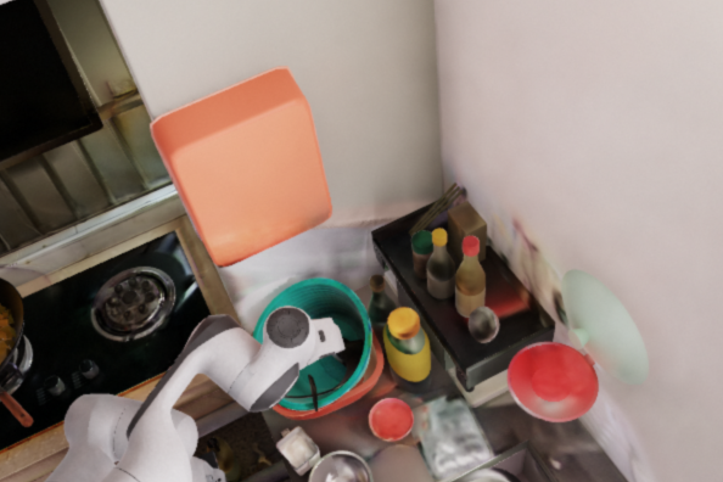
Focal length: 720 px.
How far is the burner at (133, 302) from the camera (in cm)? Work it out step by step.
Real size ≈ 23.4 cm
Edges: (92, 324), (173, 283)
Apparent size = √((173 − 92)² + (324 − 283)²) = 91 px
Distance from the camera = focal length × real size ÷ apparent size = 720 × 23.4 ÷ 91 = 185.1 cm
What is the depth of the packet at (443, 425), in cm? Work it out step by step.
Real size ≈ 15.7 cm
Edges: (433, 401), (462, 470)
Apparent size = √((462 − 433)² + (470 − 401)²) = 75 px
Distance from the camera = focal length × real size ÷ apparent size = 720 × 15.7 ÷ 75 = 150.7 cm
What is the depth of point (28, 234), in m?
1.99
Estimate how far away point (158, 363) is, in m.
1.79
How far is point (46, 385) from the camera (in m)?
1.75
